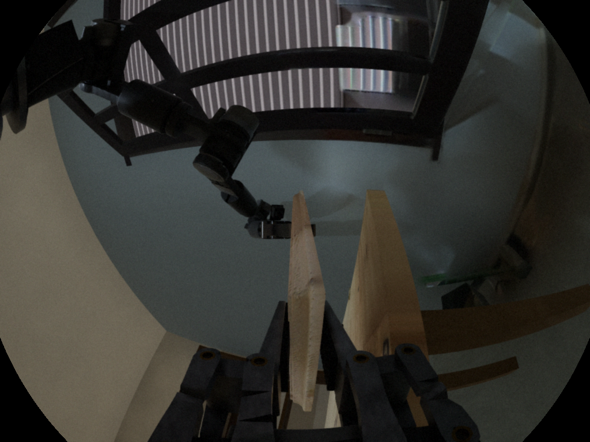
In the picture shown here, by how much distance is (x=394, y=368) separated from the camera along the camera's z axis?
0.200 ft

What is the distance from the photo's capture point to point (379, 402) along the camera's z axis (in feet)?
0.14

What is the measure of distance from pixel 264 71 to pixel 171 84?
0.836ft

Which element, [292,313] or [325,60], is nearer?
[292,313]

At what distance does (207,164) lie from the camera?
349 mm

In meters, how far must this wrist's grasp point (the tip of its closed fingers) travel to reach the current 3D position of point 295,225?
0.10

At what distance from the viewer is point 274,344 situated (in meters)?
0.08

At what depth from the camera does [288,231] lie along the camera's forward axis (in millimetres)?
358

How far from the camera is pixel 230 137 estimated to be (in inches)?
14.20

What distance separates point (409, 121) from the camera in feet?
1.67

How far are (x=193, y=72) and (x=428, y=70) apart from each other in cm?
55.3

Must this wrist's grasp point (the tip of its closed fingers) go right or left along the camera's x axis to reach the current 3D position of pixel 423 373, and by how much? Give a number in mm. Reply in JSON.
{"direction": "right", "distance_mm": 36}

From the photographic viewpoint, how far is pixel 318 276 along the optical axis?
0.11 metres

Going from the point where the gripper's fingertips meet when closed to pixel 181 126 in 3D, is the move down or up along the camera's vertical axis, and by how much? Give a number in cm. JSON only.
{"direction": "up", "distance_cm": 24.9}

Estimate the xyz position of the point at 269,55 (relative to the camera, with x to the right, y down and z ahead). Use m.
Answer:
(-0.055, -0.358, 0.376)

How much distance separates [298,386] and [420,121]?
64.9cm

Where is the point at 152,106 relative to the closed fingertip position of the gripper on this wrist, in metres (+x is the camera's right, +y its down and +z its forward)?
(-0.268, -0.274, 0.171)

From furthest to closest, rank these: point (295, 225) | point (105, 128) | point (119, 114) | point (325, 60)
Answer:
point (105, 128), point (119, 114), point (325, 60), point (295, 225)

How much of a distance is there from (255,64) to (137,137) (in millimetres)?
581

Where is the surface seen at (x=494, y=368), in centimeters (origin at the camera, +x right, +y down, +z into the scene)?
(75.2, 55.4, 43.6)

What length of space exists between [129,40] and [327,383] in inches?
22.44

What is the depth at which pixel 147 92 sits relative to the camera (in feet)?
0.97

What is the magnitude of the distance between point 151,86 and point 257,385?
1.602 ft

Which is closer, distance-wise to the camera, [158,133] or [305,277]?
[305,277]

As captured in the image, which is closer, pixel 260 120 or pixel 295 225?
pixel 295 225

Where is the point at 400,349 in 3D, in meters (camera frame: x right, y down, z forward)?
(0.040, 0.049, 0.067)

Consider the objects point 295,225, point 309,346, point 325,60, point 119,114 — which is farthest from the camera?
point 119,114
